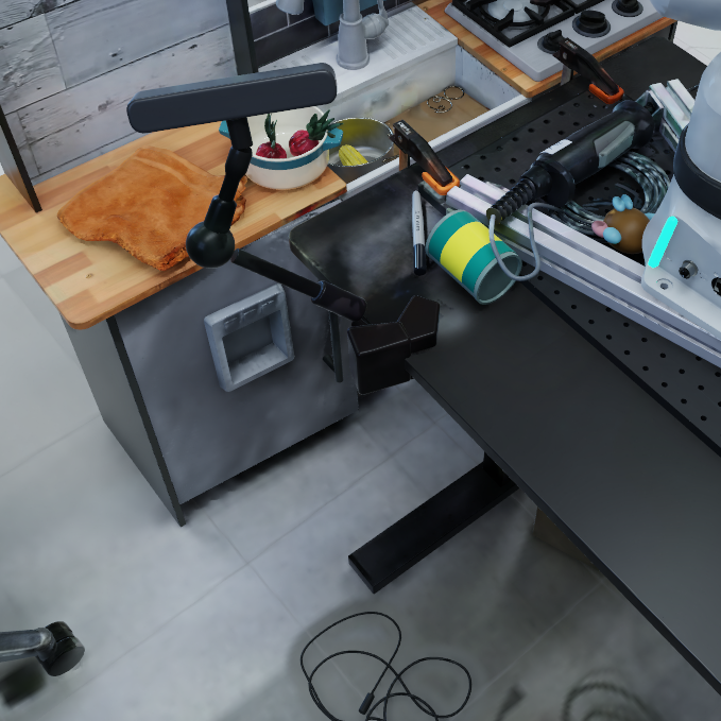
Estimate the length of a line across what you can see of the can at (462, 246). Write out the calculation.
True span ≈ 10.4 cm
Opposite edges: (436, 223), (509, 289)
Apparent span = √((509 - 436)² + (289 - 223)²) = 98 px
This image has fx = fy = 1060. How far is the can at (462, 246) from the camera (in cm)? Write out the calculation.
Depth = focal length × true span / apparent span = 1060 × 10.4 / 98 = 112.5 cm
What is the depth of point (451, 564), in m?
1.698
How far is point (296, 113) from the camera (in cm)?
144.5
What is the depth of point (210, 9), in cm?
140.5
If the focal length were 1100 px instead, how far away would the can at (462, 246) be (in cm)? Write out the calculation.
Depth = focal length × true span / apparent span = 1100 × 10.4 / 98 = 116.7 cm
